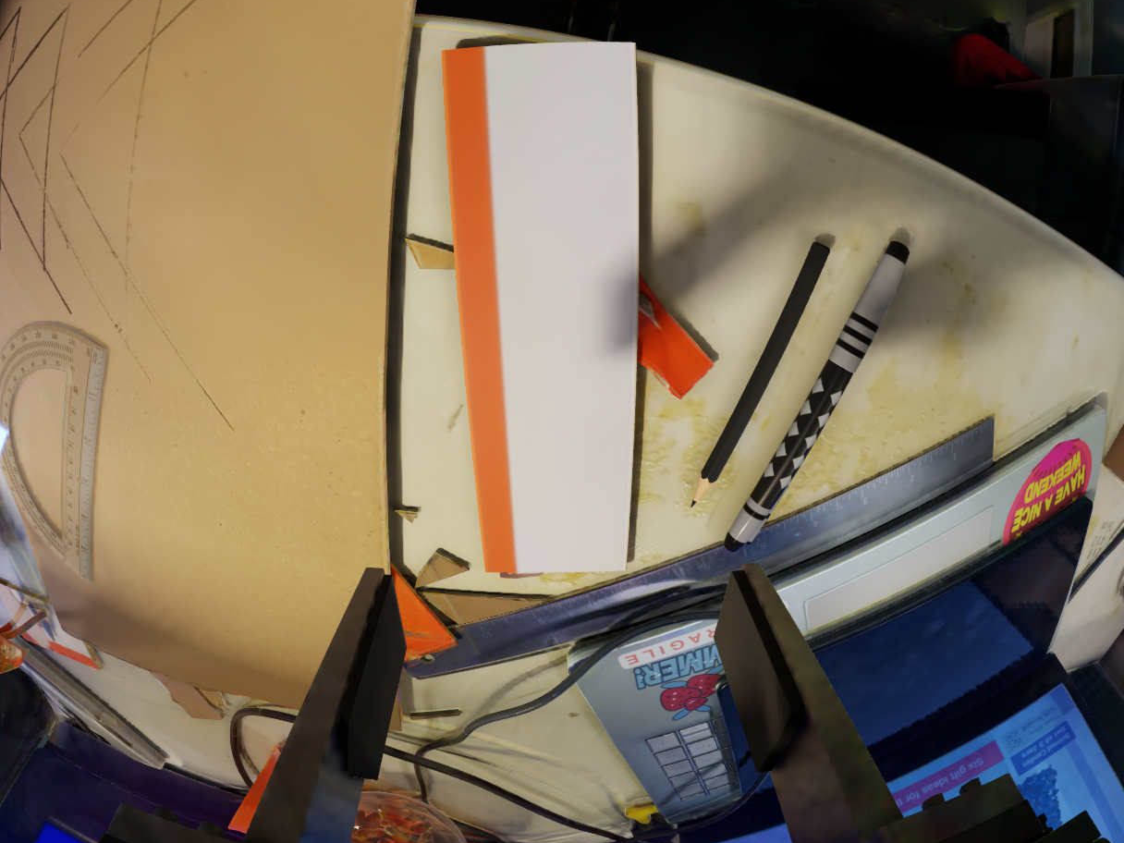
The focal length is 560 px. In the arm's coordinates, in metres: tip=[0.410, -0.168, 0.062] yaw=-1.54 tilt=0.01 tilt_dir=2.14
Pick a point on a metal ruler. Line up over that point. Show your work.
Metal ruler: at (845, 511)
Where the gripper would land: (554, 442)
Gap right in the image ≈ 0.130 m
Gap up in the image ≈ -0.037 m
Image right, in the arm's axes = (cos(yaw), sin(yaw)) = (cos(-1.54), sin(-1.54)) = (0.031, -1.000)
Image up, in the arm's axes = (-sin(yaw), cos(yaw)) = (1.000, 0.031)
Move = gap right * image right + gap up * image up = 0.130 * (0.031, -1.000) + (-0.037) * (1.000, 0.031) = (-0.033, -0.131) m
New position = tip + move = (0.410, -0.168) + (-0.033, -0.131) = (0.377, -0.299) m
Distance to move = sqrt((-0.033)^2 + (-0.131)^2) = 0.135 m
Lined up before moving (within 0.02 m)? 0.135 >= 0.02, so no
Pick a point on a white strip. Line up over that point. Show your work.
White strip: at (531, 278)
Where the gripper would land: (554, 442)
Gap right in the image ≈ -0.008 m
Gap up in the image ≈ 0.059 m
Image right, in the arm's axes = (cos(yaw), sin(yaw)) = (cos(-1.54), sin(-1.54)) = (0.031, -1.000)
Image up, in the arm's axes = (-sin(yaw), cos(yaw)) = (1.000, 0.031)
Move = gap right * image right + gap up * image up = -0.008 * (0.031, -1.000) + 0.059 * (1.000, 0.031) = (0.059, 0.010) m
New position = tip + move = (0.410, -0.168) + (0.059, 0.010) = (0.469, -0.158) m
Distance to move = sqrt(0.059^2 + 0.010^2) = 0.060 m
Lined up before moving (within 0.02 m)? 0.060 >= 0.02, so no
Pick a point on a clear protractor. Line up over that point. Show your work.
Clear protractor: at (18, 355)
Where the gripper would land: (554, 442)
Gap right in the image ≈ -0.247 m
Gap up in the image ≈ 0.038 m
Image right, in the arm's axes = (cos(yaw), sin(yaw)) = (cos(-1.54), sin(-1.54)) = (0.031, -1.000)
Image up, in the arm's axes = (-sin(yaw), cos(yaw)) = (1.000, 0.031)
Move = gap right * image right + gap up * image up = -0.247 * (0.031, -1.000) + 0.038 * (1.000, 0.031) = (0.030, 0.248) m
New position = tip + move = (0.410, -0.168) + (0.030, 0.248) = (0.440, 0.080) m
Distance to move = sqrt(0.030^2 + 0.248^2) = 0.250 m
Lined up before moving (within 0.02 m)? 0.250 >= 0.02, so no
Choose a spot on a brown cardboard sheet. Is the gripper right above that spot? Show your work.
Brown cardboard sheet: at (103, 149)
Where the gripper would land: (554, 442)
Gap right in the image ≈ -0.167 m
Gap up in the image ≈ 0.118 m
Image right, in the arm's axes = (cos(yaw), sin(yaw)) = (cos(-1.54), sin(-1.54)) = (0.031, -1.000)
Image up, in the arm's axes = (-sin(yaw), cos(yaw)) = (1.000, 0.031)
Move = gap right * image right + gap up * image up = -0.167 * (0.031, -1.000) + 0.118 * (1.000, 0.031) = (0.113, 0.171) m
New position = tip + move = (0.410, -0.168) + (0.113, 0.171) = (0.523, 0.003) m
Distance to move = sqrt(0.113^2 + 0.171^2) = 0.205 m
Lined up (within 0.02 m)? 0.205 >= 0.02, so no
